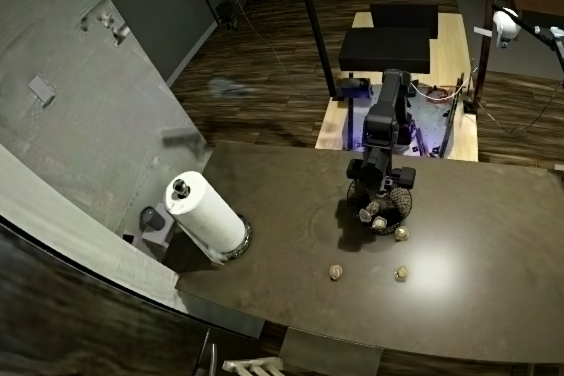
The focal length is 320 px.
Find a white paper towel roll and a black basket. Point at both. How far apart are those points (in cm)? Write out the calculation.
White paper towel roll: pixel (198, 207), depth ~ 83.5 cm
Black basket: pixel (375, 232), depth ~ 91.6 cm
Offset across the image ~ 50.4 cm
Depth offset = 91.6 - 83.5 = 8.1 cm
Straight-line distance = sqrt(offset across the image**2 + depth offset**2) = sqrt(50.4**2 + 8.1**2) = 51.0 cm
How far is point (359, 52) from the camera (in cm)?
152.2
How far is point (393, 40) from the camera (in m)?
1.51
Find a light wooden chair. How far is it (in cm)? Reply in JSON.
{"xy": [351, 366], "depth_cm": 98.4}
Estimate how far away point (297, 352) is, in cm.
107.0
